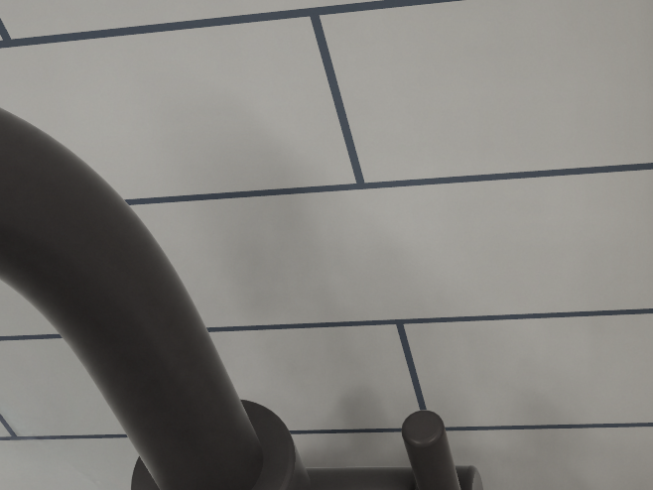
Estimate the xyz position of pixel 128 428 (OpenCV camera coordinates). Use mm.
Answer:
(-33, 31, 190)

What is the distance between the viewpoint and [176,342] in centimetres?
17.7

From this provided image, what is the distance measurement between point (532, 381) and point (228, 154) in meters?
0.08

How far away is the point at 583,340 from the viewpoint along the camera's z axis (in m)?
0.21

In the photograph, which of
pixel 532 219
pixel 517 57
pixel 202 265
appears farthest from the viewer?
pixel 202 265

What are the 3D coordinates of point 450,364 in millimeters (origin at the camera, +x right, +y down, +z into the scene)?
(25, 24, 225)

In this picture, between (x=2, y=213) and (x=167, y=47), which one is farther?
(x=167, y=47)

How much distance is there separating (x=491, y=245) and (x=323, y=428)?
0.231 ft

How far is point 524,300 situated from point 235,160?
6.0 centimetres

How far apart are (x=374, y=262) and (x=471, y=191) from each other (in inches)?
1.01

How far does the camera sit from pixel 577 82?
0.554ft

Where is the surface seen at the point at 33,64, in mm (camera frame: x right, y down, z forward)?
(-47, -29, 180)

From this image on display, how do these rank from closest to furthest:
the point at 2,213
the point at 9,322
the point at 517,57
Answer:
the point at 2,213 < the point at 517,57 < the point at 9,322

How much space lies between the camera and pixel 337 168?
18.9cm

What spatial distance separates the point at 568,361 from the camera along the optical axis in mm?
219

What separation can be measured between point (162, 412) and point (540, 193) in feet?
0.24

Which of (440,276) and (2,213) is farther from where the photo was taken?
(440,276)

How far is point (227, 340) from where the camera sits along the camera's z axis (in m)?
0.23

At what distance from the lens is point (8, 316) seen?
232 mm

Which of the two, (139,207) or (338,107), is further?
(139,207)

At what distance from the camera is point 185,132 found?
7.37 inches

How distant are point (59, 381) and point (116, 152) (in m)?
0.07

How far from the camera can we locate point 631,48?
163 mm
